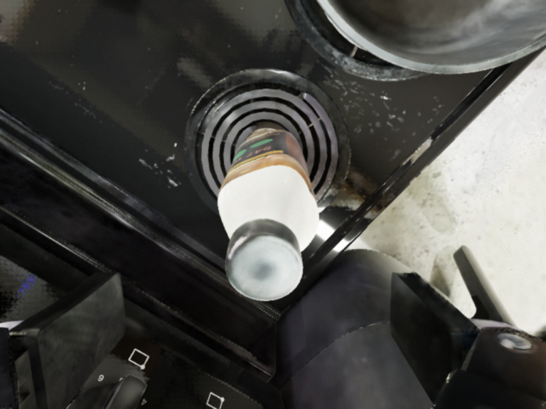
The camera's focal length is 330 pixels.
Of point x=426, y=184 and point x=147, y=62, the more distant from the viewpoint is point x=426, y=184.
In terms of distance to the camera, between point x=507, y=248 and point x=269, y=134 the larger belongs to point x=507, y=248.
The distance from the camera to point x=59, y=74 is 0.341 m.
